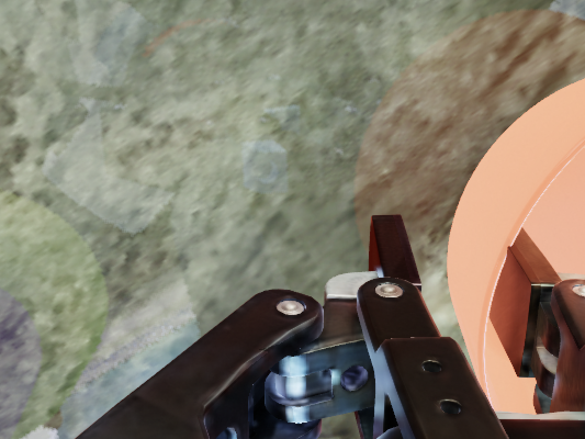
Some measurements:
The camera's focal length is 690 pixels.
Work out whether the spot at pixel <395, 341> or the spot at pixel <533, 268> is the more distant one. spot at pixel <533, 268>
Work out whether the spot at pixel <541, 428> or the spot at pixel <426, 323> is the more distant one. spot at pixel <426, 323>
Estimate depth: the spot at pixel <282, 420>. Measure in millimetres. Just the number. 128
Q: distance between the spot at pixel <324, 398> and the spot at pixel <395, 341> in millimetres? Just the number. 27
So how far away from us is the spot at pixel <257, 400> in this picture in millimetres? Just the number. 131
